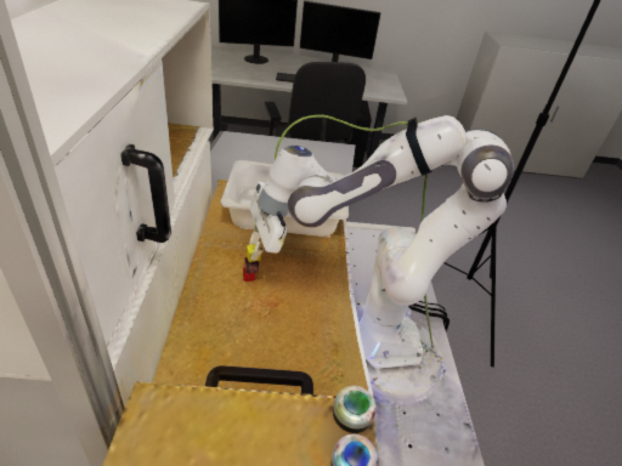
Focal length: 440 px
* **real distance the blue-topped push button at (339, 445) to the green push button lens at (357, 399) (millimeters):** 85
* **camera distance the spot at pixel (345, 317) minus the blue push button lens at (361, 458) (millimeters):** 546
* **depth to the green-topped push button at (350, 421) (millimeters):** 723
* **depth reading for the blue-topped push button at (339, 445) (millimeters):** 686
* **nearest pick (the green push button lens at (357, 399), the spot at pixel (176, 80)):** green push button lens at (357, 399)
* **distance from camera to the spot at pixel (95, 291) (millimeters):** 711
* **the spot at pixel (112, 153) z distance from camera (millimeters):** 721
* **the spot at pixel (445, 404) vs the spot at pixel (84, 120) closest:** spot at pixel (84, 120)
